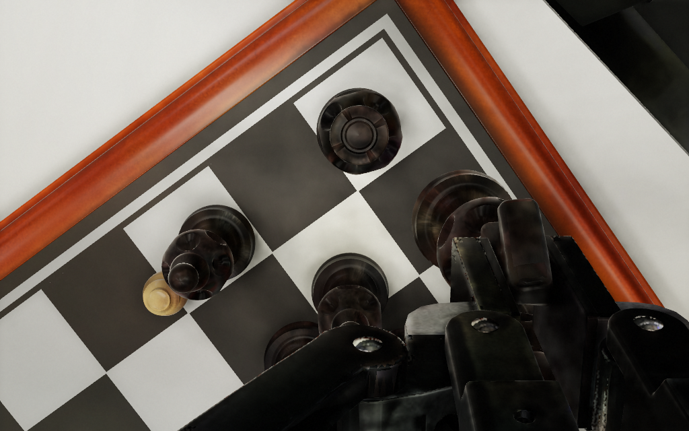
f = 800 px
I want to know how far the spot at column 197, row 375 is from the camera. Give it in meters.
0.303 meters or so.

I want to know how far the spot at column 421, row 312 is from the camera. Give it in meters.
0.139 meters or so.

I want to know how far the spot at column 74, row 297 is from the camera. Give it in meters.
0.299 meters or so.

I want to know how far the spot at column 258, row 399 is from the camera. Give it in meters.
0.103 meters or so.

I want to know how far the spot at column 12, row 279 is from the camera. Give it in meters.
0.298 meters or so.

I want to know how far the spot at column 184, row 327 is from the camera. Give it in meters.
0.300 meters or so.

